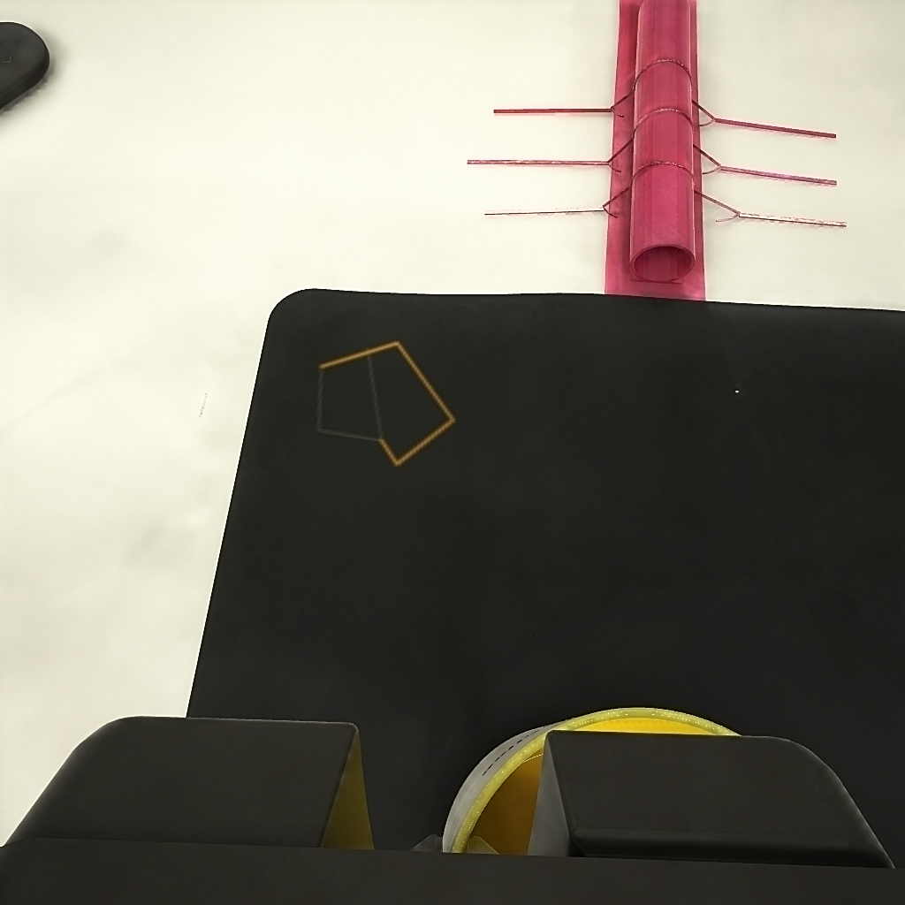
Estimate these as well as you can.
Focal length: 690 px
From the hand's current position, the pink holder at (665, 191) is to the right.
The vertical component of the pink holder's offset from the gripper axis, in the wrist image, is 13.3 centimeters up.
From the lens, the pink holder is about 28.7 centimeters away.
